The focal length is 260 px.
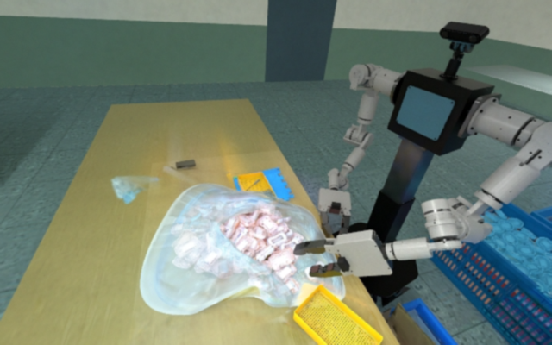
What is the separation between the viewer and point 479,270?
166.4 centimetres

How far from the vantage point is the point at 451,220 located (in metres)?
0.671

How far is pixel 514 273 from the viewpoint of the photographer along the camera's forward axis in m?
1.471

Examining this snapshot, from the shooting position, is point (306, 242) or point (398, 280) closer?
point (306, 242)

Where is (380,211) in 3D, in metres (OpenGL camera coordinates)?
(0.595, -0.223, -1.474)

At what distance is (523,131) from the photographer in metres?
0.867

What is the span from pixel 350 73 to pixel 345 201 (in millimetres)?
687

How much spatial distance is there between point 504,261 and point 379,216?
78.3 cm

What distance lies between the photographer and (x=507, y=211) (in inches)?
77.93

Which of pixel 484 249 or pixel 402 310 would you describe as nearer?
pixel 402 310

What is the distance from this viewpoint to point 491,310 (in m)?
1.645

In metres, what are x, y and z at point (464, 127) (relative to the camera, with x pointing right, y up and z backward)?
(0.718, 0.173, -0.990)

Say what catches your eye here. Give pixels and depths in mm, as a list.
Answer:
- translucent plastic bag (191, 227): 1000 mm
- pink housing (278, 242): 1068 mm
- yellow perforated tray (341, 307): 883 mm

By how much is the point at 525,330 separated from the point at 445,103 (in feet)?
4.777

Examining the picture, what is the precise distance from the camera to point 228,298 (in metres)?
0.878

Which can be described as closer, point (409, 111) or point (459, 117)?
point (459, 117)

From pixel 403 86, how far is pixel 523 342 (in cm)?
164.7

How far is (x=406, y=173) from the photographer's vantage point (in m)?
1.279
